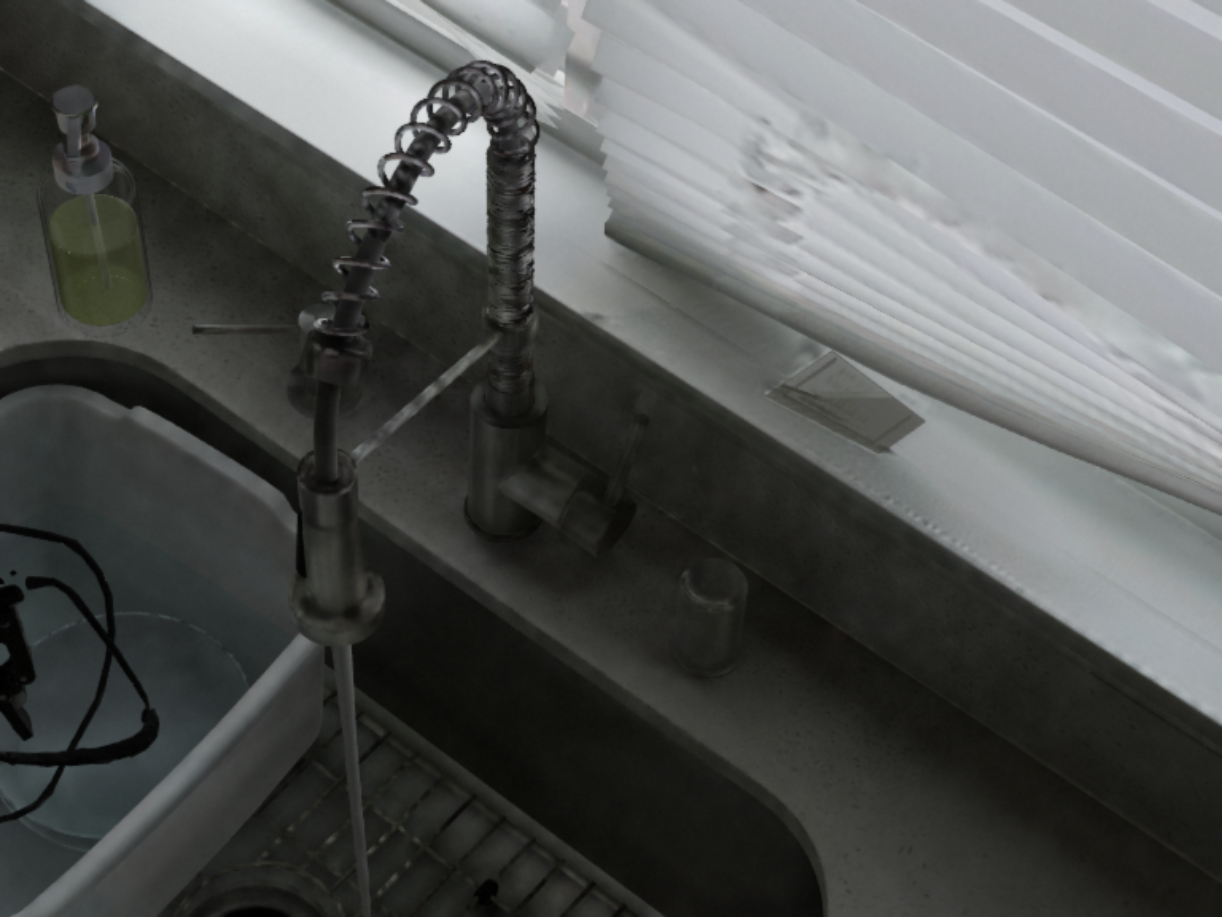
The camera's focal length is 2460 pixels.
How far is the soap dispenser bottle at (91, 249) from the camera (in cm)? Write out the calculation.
True span ≈ 6.4 cm
Opposite edges: (48, 256), (144, 242)
Span in the image = √((144 − 48)² + (256 − 242)²) = 97 px
Depth = focal length × true span / span in the image = 2460 × 6.4 / 97 = 162.3 cm
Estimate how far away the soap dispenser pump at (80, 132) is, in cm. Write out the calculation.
True span ≈ 7.3 cm
Opposite edges: (78, 86), (84, 193)
Span in the image = √((84 − 78)² + (193 − 86)²) = 107 px
Depth = focal length × true span / span in the image = 2460 × 7.3 / 107 = 167.8 cm
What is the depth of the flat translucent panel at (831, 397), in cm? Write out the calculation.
True span ≈ 7.4 cm
Opposite edges: (798, 372), (893, 443)
Span in the image = √((893 − 798)² + (443 − 372)²) = 119 px
Depth = focal length × true span / span in the image = 2460 × 7.4 / 119 = 153.0 cm
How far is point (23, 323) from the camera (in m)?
1.70
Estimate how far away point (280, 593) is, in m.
1.69
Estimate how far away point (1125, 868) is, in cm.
147.4
